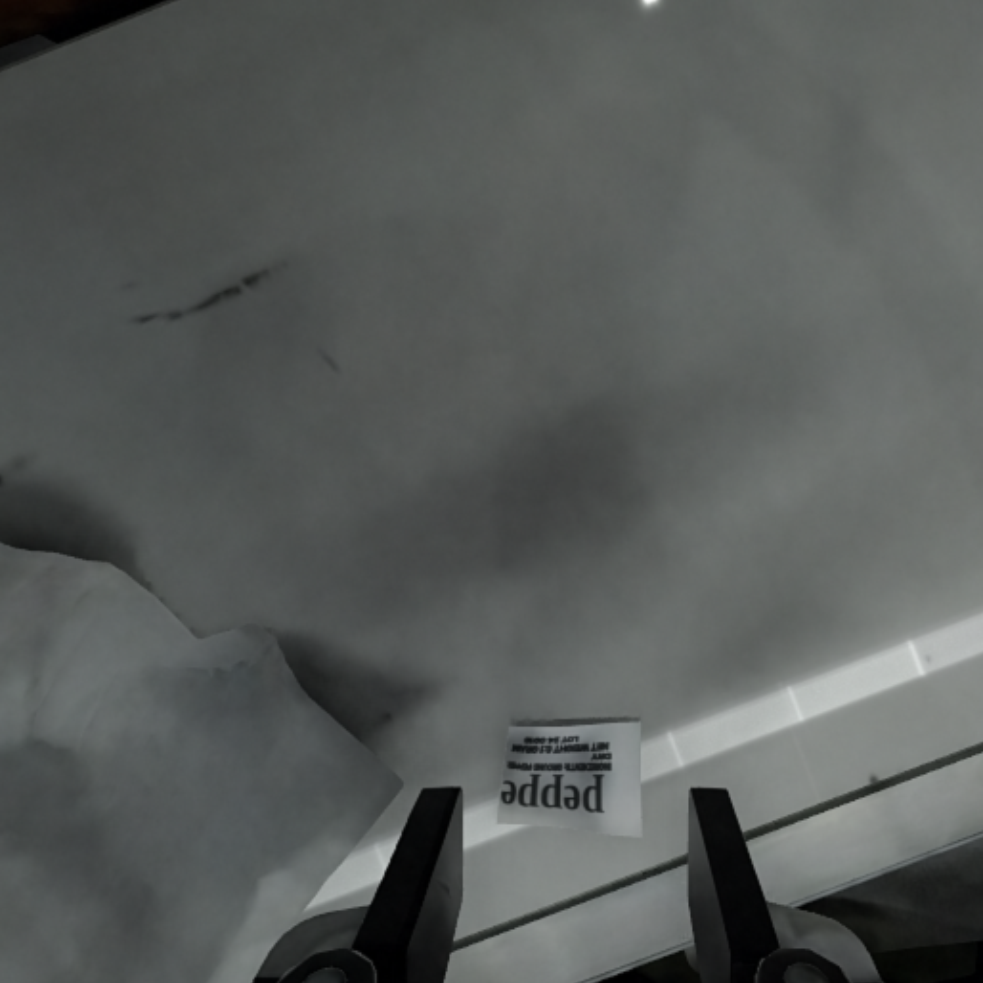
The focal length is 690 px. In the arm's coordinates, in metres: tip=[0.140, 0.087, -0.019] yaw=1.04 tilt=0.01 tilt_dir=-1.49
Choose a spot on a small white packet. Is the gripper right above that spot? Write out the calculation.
Small white packet: pixel (549, 767)
Spot straight below the gripper: (577, 787)
Error right in the picture: about -0.005 m
Error up in the picture: about 0.005 m
Picture right, in the arm's axes = (cos(yaw), sin(yaw)) = (cos(1.04), sin(1.04)) = (0.506, 0.862)
Picture up, in the arm's axes = (-sin(yaw), cos(yaw)) = (-0.862, 0.506)
Move = error right * picture right + error up * picture up = -0.005 * (0.506, 0.862) + 0.005 * (-0.862, 0.506) = (-0.007, -0.002) m
Goal = tip + move = (0.140, 0.087) + (-0.007, -0.002) = (0.133, 0.085) m
Distance to move = sqrt((-0.007)^2 + (-0.002)^2) = 0.007 m
Lined up (within 0.02 m)? 0.007 < 0.02, so yes
